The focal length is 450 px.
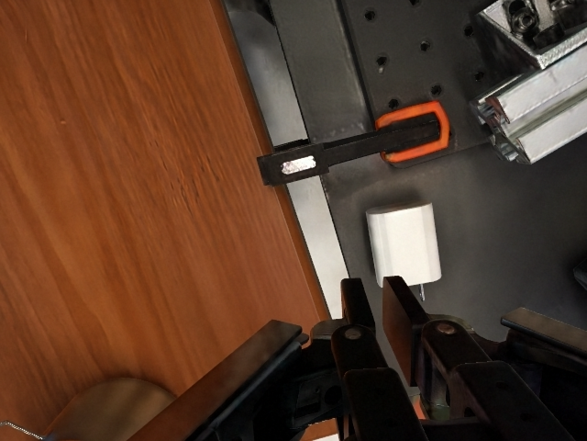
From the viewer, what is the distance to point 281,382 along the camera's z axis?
113mm

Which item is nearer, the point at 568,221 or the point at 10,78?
the point at 10,78

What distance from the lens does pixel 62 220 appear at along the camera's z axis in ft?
0.88

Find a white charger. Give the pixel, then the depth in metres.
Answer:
(406, 233), 0.262 metres

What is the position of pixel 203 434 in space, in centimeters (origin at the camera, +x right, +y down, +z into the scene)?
(-1.7, 4.1, 8.5)

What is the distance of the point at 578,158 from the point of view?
10.85 inches

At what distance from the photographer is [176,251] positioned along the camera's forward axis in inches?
10.70

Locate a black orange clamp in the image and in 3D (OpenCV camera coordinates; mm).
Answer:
(422,130), at (70, -49, 243)

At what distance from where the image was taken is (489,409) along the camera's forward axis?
0.09m

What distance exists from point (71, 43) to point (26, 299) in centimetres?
15.8

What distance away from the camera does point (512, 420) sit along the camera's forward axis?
3.24 inches

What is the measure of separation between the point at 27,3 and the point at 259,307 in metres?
0.22

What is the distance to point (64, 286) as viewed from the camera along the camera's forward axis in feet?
0.91

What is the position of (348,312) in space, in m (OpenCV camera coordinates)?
(0.017, 0.029, 0.139)

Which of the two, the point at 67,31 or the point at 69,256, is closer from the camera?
the point at 67,31

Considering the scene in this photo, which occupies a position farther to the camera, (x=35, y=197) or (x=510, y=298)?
(x=510, y=298)

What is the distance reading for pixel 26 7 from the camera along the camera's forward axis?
246 millimetres

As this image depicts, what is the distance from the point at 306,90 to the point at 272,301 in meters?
0.13

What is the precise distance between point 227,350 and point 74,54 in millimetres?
196
